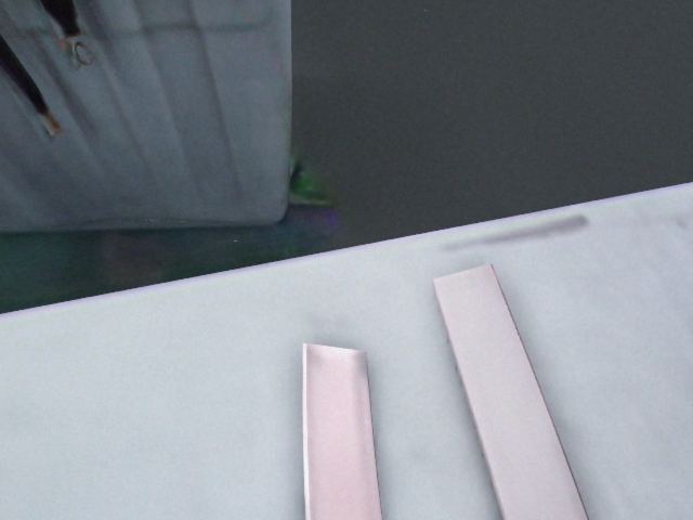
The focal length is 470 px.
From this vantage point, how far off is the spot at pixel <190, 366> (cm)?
The spot at pixel <190, 366> sits about 12.9 cm away.
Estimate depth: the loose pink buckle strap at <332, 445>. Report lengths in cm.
Close to 11.3 cm.
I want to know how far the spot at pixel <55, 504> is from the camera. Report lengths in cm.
It's 11.1 cm away.
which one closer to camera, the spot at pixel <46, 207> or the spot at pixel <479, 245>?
The spot at pixel <479, 245> is nearer the lens.
